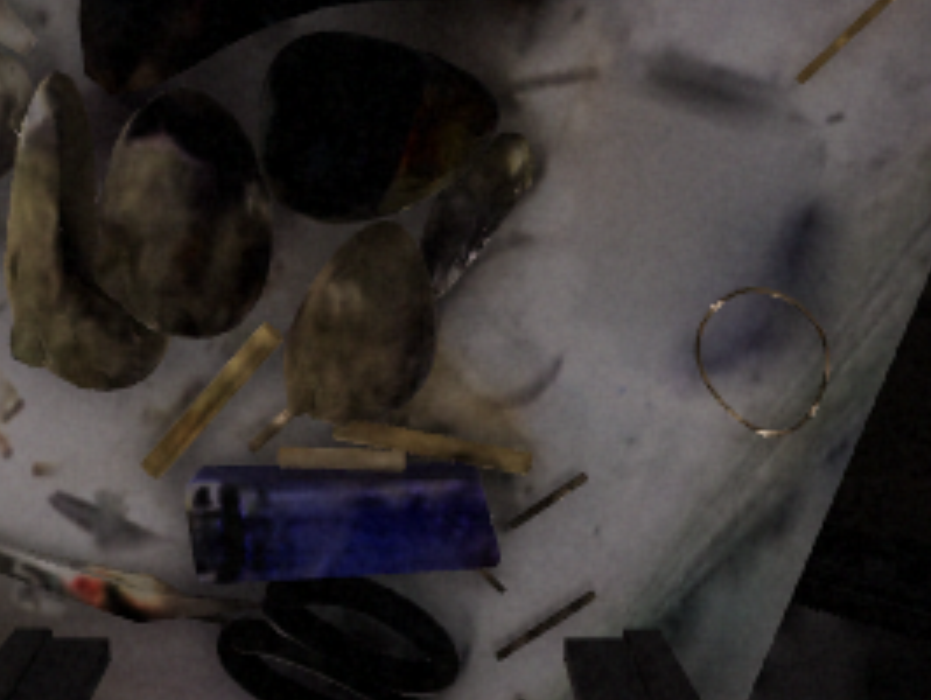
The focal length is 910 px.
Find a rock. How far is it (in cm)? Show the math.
Pixel: (341, 372)
Edge pixels: (360, 231), (360, 420)
Apparent size = 420 - 231 = 189 px
Actual size ≈ 5.2 cm
Distance = focal length · actual size / apparent size = 910 · 5.2 / 189 = 25.0 cm
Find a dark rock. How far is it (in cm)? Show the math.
Pixel: (330, 134)
Edge pixels: (256, 127), (500, 127)
Apparent size = 500 - 256 = 244 px
Actual size ≈ 6.1 cm
Distance = focal length · actual size / apparent size = 910 · 6.1 / 244 = 22.8 cm
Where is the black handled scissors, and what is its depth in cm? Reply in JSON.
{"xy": [47, 572], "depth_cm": 27.5}
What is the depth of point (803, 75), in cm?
25.0
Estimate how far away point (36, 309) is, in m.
0.239
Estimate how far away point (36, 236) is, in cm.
23.6
